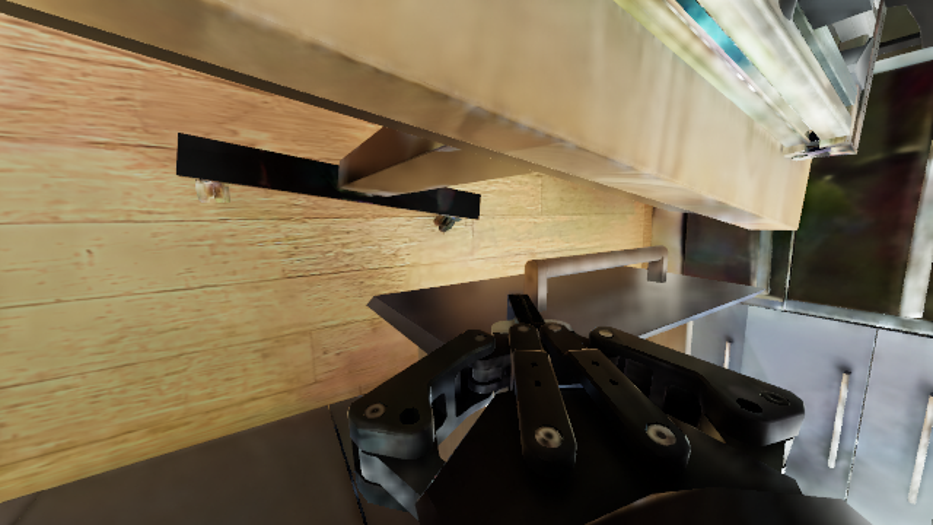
### The spot at pixel 591,323 sits on which side of the fingers, left or right? Format: JSON
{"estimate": "right"}

### fingertips to the spot at pixel 410,312, forward component along the gripper's axis only, in meters? Format: JSON
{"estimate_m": 0.059}

### Sideways, where's the spot at pixel 458,290 compared to the fingertips, in meters? Format: JSON Count left as positive.
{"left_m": 0.030}

### How far away along the pointing direction is the spot at pixel 458,290 from the gripper fingertips, in meters? Format: JSON
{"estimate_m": 0.117}

